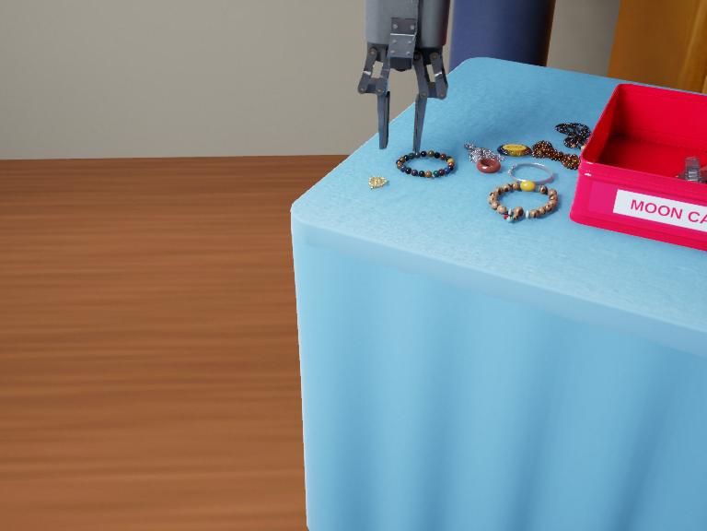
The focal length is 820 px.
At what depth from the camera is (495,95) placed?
1.164 m

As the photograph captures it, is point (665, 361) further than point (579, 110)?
No

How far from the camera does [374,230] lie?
0.840 m

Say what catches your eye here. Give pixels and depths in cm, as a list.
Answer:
- tan bead bracelet [502,208]: 86.5 cm
- multicolour bead bracelet [404,170]: 94.9 cm
- tangled necklace [479,155]: 98.6 cm
- dark bead necklace [573,135]: 103.1 cm

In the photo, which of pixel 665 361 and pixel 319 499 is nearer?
pixel 665 361

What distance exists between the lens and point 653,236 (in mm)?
831

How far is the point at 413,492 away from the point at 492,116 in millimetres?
498

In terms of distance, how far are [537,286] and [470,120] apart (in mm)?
387

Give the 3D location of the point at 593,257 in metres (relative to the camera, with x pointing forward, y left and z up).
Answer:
(0.802, -0.235, 0.008)

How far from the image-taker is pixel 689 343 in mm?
719

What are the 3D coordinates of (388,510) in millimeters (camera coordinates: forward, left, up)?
(1031, -45, -307)

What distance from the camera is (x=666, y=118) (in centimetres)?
101.1

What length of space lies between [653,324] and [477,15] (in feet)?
2.715

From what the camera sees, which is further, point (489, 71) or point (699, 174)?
point (489, 71)

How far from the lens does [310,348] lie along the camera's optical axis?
949 millimetres

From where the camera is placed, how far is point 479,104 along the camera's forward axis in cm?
113.4

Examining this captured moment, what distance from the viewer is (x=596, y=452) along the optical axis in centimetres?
82.6

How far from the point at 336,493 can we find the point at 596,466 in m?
0.356
